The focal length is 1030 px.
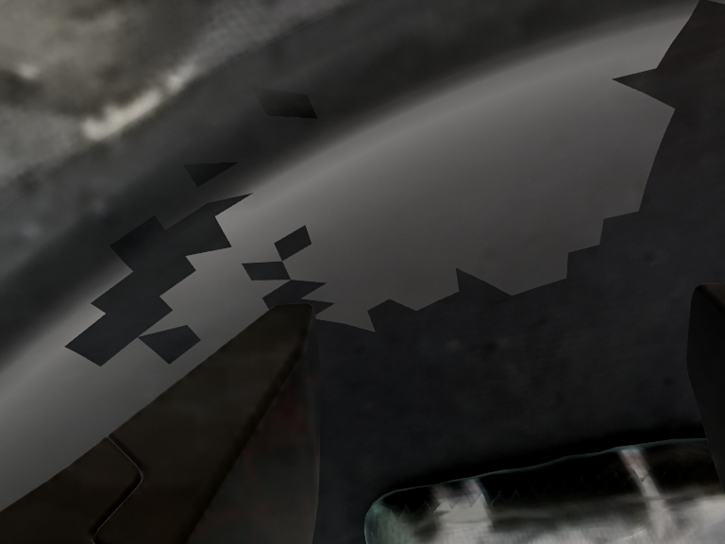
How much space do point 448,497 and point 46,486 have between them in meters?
0.178

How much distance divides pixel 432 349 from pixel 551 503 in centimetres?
4.9

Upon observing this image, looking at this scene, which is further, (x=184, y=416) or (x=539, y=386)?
(x=539, y=386)

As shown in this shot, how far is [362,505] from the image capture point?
24.4 cm

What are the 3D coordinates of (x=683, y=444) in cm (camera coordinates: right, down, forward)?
(7.9, 4.2, 25.2)

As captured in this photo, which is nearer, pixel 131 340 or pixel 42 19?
pixel 42 19

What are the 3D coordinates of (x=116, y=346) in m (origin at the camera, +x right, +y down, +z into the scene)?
(-0.038, 0.012, 0.162)

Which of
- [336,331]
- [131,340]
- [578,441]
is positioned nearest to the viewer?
[131,340]

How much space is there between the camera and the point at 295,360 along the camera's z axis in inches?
3.58

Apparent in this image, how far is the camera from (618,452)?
0.250 metres

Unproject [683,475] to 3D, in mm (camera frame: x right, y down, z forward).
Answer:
(77, 49, 244)

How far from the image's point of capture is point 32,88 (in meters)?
0.132

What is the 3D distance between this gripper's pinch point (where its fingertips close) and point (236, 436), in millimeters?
43

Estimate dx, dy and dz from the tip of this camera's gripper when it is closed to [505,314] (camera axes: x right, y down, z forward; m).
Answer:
(0.016, 0.002, 0.114)

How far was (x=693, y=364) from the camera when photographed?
0.107 m

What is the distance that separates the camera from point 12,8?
133 mm

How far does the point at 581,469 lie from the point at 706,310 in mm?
152

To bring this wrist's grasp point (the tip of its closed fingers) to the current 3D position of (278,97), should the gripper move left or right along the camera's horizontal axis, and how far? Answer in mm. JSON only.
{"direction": "left", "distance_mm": 26}

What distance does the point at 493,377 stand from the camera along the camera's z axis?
0.237 m

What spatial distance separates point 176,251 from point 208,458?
0.079 metres

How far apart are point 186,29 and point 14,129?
2.5cm

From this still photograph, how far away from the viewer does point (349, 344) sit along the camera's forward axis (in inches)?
8.26

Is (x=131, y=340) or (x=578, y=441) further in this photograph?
(x=578, y=441)

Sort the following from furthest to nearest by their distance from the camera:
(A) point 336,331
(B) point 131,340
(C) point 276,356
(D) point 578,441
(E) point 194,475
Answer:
1. (D) point 578,441
2. (A) point 336,331
3. (B) point 131,340
4. (C) point 276,356
5. (E) point 194,475

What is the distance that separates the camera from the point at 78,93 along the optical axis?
0.132m

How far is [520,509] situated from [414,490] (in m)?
0.025

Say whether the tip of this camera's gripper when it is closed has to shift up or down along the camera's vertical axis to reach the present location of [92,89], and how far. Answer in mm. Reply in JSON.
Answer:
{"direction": "up", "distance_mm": 31}
